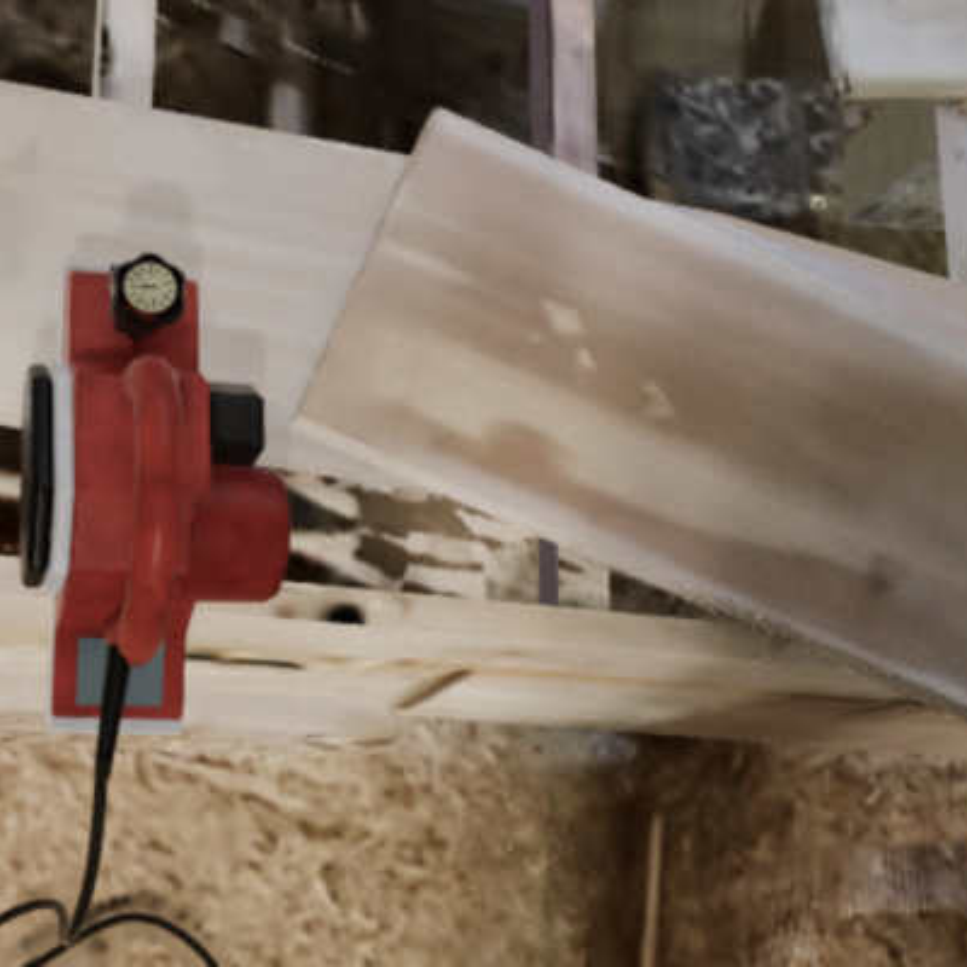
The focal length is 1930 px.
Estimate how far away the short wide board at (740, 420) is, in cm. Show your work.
Actual span ~ 23.1 cm
Edge pixels: (667, 592), (806, 270)
Apparent span = sqrt((806 - 667)**2 + (592 - 270)**2) = 351 px
Depth = focal length * actual span / apparent span = 1930 * 23.1 / 351 = 127.0 cm
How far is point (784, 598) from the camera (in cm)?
118.1
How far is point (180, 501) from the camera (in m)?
0.95
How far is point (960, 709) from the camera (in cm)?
120.4
